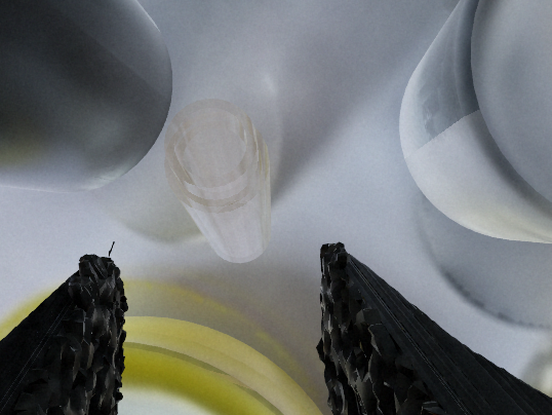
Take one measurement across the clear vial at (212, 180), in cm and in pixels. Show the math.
Real size ≈ 1.6 cm
Opposite edges: (168, 182), (269, 179)
Size in the image = √((269 - 168)² + (182 - 179)²) = 101 px
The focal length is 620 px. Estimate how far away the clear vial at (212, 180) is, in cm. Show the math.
Distance from the camera = focal length · real size / size in the image = 620 · 1.6 / 101 = 9.8 cm
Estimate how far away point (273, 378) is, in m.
0.148
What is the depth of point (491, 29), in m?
0.091
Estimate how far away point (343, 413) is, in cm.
8.7
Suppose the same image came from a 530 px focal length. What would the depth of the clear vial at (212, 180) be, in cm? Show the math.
Distance from the camera = focal length · real size / size in the image = 530 · 1.6 / 101 = 8.4 cm
